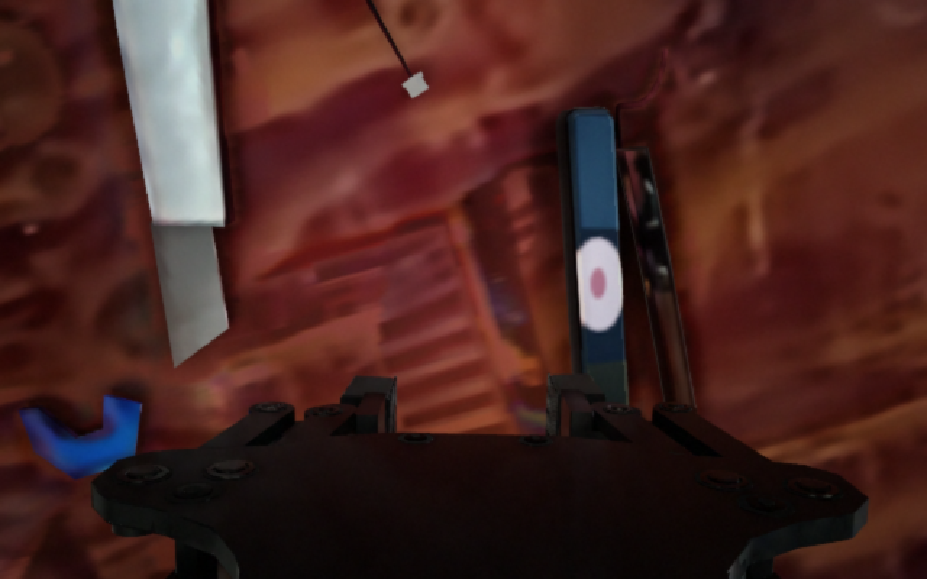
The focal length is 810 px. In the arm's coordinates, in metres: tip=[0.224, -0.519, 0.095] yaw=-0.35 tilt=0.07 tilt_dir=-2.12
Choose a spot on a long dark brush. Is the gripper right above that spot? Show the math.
Long dark brush: at (648, 219)
Where the gripper would land: (472, 345)
Gap right in the picture ~ 0.043 m
Gap up in the picture ~ 0.035 m
Picture right, in the arm's axes = (cos(yaw), sin(yaw)) = (cos(-0.35), sin(-0.35)) = (0.939, -0.343)
Picture up, in the arm's axes = (-sin(yaw), cos(yaw)) = (0.343, 0.939)
Move = gap right * picture right + gap up * picture up = 0.043 * (0.939, -0.343) + 0.035 * (0.343, 0.939) = (0.052, 0.018) m
Goal = tip + move = (0.224, -0.519) + (0.052, 0.018) = (0.276, -0.501) m
Distance to move = sqrt(0.052**2 + 0.018**2) = 0.055 m
Lined up (within 0.02 m)? 0.055 >= 0.02, so no
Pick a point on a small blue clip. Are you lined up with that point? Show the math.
Small blue clip: at (57, 436)
Where the gripper would land: (472, 345)
Gap right in the picture ~ -0.113 m
Gap up in the picture ~ -0.024 m
Picture right, in the arm's axes = (cos(yaw), sin(yaw)) = (cos(-0.35), sin(-0.35)) = (0.939, -0.343)
Picture up, in the arm's axes = (-sin(yaw), cos(yaw)) = (0.343, 0.939)
Move = gap right * picture right + gap up * picture up = -0.113 * (0.939, -0.343) + (-0.024) * (0.343, 0.939) = (-0.114, 0.016) m
Goal = tip + move = (0.224, -0.519) + (-0.114, 0.016) = (0.110, -0.503) m
Distance to move = sqrt((-0.114)**2 + 0.016**2) = 0.115 m
Lined up (within 0.02 m)? 0.115 >= 0.02, so no
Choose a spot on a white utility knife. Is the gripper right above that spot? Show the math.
White utility knife: at (174, 172)
Where the gripper would land: (472, 345)
Gap right in the picture ~ -0.074 m
Gap up in the picture ~ 0.046 m
Picture right, in the arm's axes = (cos(yaw), sin(yaw)) = (cos(-0.35), sin(-0.35)) = (0.939, -0.343)
Picture up, in the arm's axes = (-sin(yaw), cos(yaw)) = (0.343, 0.939)
Move = gap right * picture right + gap up * picture up = -0.074 * (0.939, -0.343) + 0.046 * (0.343, 0.939) = (-0.054, 0.069) m
Goal = tip + move = (0.224, -0.519) + (-0.054, 0.069) = (0.170, -0.450) m
Distance to move = sqrt((-0.054)**2 + 0.069**2) = 0.088 m
Lined up (within 0.02 m)? 0.088 >= 0.02, so no
